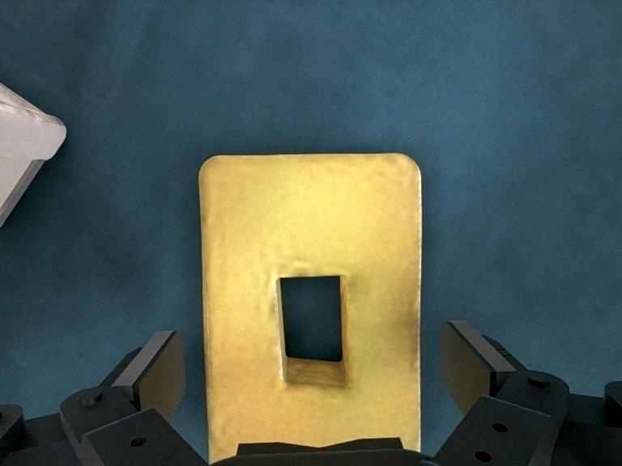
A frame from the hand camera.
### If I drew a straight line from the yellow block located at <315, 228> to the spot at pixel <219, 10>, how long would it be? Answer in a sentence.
Measured point to point, the yellow block located at <315, 228> and the spot at pixel <219, 10> are 8.8 cm apart.

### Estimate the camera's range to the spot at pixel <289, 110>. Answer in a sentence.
The camera sees the spot at pixel <289, 110> at a depth of 16.0 cm.

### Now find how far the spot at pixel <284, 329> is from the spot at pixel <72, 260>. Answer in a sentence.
The direct distance between the spot at pixel <72, 260> and the spot at pixel <284, 329> works out to 8.4 cm.

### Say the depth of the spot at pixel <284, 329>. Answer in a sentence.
From the viewpoint of this photo, the spot at pixel <284, 329> is 16.7 cm away.

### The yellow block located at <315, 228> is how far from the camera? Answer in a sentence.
The z-distance from the camera to the yellow block located at <315, 228> is 13.9 cm.

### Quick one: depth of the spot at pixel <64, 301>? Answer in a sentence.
The spot at pixel <64, 301> has a depth from the camera of 16.4 cm.

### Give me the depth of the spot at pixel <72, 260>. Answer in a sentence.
Looking through the camera, the spot at pixel <72, 260> is about 16.2 cm away.

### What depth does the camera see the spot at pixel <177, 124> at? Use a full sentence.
The distance from the camera to the spot at pixel <177, 124> comes out to 15.9 cm.

